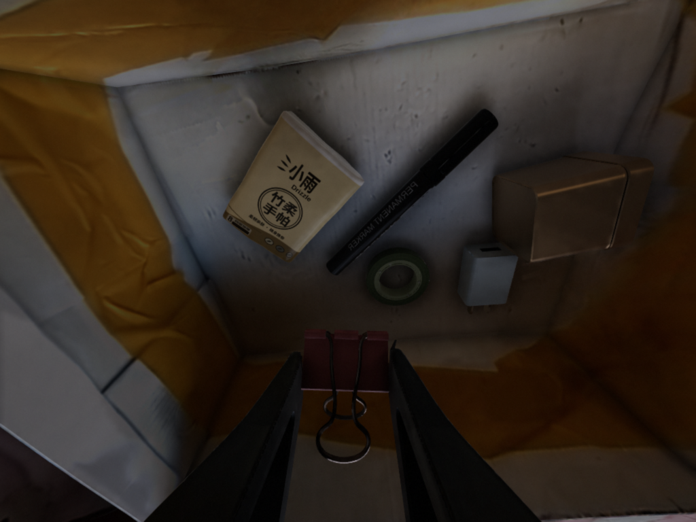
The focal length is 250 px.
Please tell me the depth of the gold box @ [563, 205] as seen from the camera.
Around 123 millimetres
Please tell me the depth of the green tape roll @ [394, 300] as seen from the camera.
Around 197 millimetres
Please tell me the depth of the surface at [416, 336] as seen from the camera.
Around 231 millimetres
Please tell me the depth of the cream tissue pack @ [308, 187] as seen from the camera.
Around 141 millimetres
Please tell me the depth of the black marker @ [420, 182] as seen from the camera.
Around 150 millimetres
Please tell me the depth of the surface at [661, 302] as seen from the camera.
Around 133 millimetres
